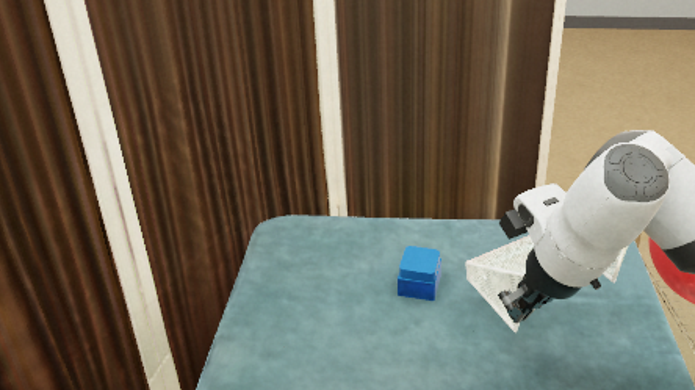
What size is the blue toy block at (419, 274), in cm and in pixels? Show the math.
Actual size ≈ 8.3 cm
Endpoints: (416, 298), (423, 247)
Size in pixels = √((423 − 416)² + (298 − 247)²) = 51 px
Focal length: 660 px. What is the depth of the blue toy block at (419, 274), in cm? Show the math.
Depth = focal length × actual size / size in pixels = 660 × 8.3 / 51 = 107.4 cm
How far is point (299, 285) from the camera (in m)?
1.107
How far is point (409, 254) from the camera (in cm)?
109.3
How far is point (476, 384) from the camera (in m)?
0.937
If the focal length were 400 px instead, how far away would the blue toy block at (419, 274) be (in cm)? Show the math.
Depth = focal length × actual size / size in pixels = 400 × 8.3 / 51 = 65.1 cm
